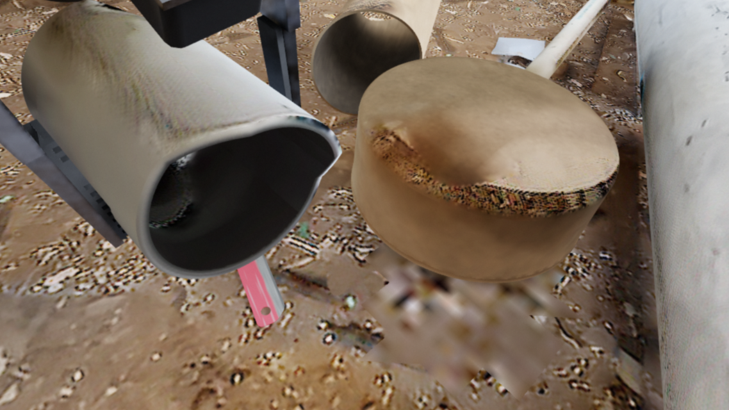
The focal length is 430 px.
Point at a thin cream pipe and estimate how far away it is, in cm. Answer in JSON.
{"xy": [552, 50], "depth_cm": 48.3}
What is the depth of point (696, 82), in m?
0.313
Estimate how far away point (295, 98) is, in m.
0.188
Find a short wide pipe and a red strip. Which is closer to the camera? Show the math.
Short wide pipe: at (201, 173), depth ~ 22.3 cm
Red strip: at (270, 295), depth ~ 25.8 cm
Compare the depths: 22.3 < 25.8
Answer: short wide pipe
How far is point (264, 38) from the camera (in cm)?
16.6
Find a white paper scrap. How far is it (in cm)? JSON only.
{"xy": [531, 47], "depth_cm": 52.5}
